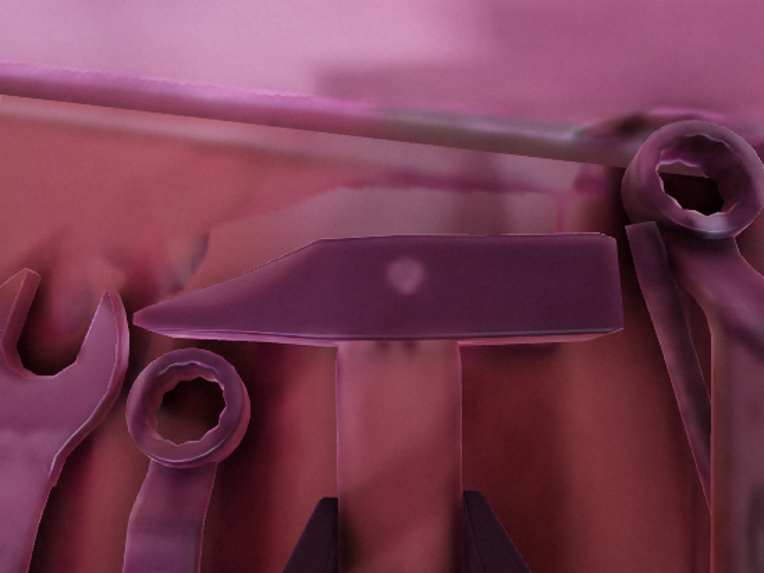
Hand cam up/down from the gripper axis for the long ring spanner located at (746, 348):
up
